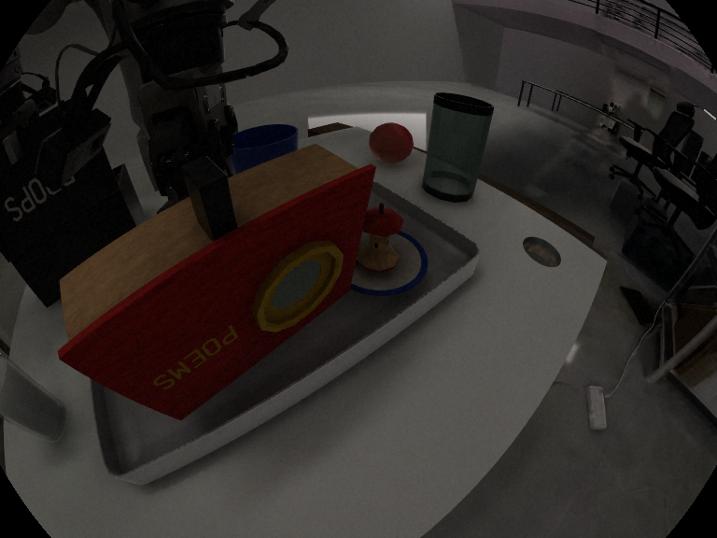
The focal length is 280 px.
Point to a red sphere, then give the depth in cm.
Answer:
(398, 148), 42.8 cm

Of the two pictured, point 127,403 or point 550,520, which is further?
point 550,520

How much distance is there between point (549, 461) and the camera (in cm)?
68.0

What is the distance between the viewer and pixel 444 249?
0.299 m

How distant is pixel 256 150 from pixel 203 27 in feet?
0.919

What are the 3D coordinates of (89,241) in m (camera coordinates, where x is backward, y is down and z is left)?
(-0.241, -0.035, 0.344)

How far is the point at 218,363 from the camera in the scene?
141 millimetres

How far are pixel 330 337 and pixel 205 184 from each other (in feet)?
0.557

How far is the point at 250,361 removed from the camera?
0.171 meters

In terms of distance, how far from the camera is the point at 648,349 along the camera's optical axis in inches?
36.96

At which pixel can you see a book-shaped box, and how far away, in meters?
(228, 252), 0.099 meters

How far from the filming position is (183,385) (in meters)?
0.124

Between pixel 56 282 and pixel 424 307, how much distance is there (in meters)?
0.464

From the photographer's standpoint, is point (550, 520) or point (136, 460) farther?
point (550, 520)

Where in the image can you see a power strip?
[597,392]

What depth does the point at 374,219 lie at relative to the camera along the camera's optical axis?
0.230 m

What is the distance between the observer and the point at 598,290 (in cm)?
126.0

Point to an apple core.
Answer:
(371, 257)

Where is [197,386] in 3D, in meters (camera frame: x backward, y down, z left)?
(-0.136, 0.069, 0.094)

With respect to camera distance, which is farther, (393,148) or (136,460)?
(393,148)

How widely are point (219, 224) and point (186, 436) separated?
0.170 metres
